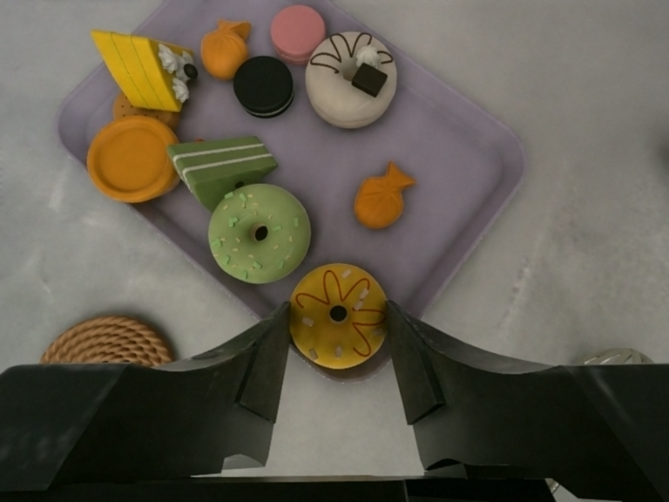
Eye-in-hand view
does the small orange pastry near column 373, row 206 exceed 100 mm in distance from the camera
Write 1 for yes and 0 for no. 1
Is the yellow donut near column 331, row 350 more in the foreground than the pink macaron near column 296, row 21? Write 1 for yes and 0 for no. 1
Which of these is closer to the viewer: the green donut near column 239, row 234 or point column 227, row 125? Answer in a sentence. It looks like the green donut near column 239, row 234 is nearer.
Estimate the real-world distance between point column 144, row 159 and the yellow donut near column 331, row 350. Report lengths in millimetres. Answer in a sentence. It's about 182 mm.
